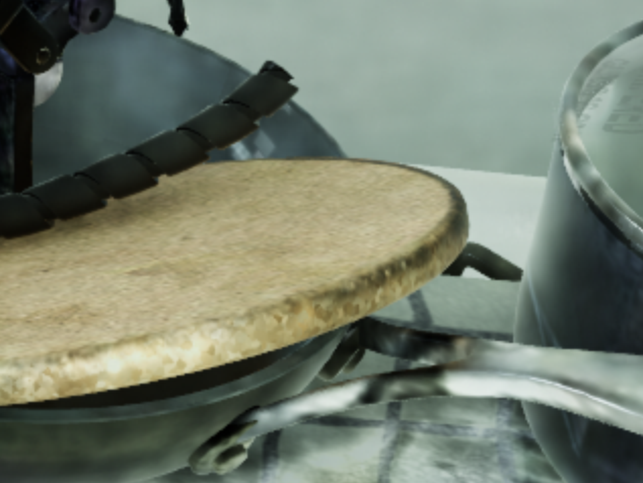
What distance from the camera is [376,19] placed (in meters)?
0.946

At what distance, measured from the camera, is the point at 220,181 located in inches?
30.98

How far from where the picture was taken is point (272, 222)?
73.1 centimetres

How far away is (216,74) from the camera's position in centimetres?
82.7

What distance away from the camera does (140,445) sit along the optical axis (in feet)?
2.260

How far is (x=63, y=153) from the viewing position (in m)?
0.838

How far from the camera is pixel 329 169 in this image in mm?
780
